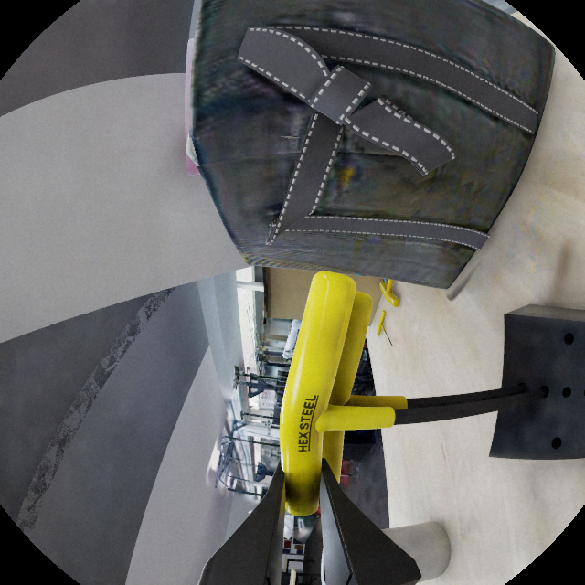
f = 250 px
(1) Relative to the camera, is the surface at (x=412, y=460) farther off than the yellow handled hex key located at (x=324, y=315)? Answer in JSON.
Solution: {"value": true}
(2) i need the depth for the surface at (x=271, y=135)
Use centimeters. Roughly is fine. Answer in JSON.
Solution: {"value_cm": 12}
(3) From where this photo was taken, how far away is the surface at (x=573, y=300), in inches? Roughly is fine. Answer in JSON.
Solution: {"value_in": 4}
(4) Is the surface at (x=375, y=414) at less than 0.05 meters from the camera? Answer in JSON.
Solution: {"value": false}
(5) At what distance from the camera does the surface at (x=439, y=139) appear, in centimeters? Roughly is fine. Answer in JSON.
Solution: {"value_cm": 9}
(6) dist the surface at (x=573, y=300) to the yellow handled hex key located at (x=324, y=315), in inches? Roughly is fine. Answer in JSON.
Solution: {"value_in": 9}
